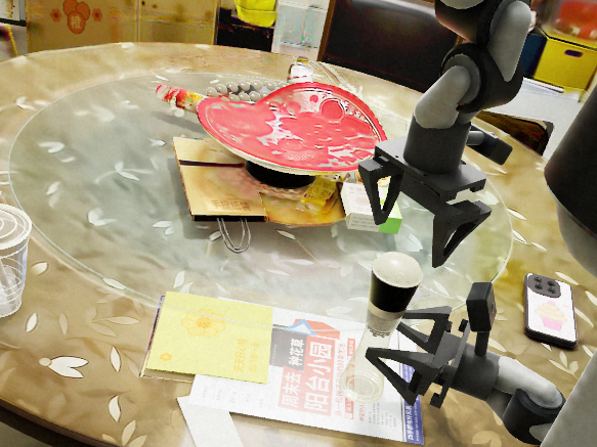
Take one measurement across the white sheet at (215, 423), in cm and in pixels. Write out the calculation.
Physical size ≈ 5.0 cm
Opposite edges: (191, 433), (230, 417)
Apparent size = sqrt((230 - 191)^2 + (433 - 417)^2) = 42 px
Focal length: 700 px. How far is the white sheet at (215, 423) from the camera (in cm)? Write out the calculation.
Distance from the camera = focal length * physical size / apparent size = 700 * 5.0 / 42 = 83.3 cm
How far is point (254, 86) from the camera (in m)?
1.286
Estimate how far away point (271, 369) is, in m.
0.895
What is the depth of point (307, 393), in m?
0.875
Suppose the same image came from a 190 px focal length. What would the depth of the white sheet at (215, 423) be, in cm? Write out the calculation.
Distance from the camera = focal length * physical size / apparent size = 190 * 5.0 / 42 = 22.6 cm
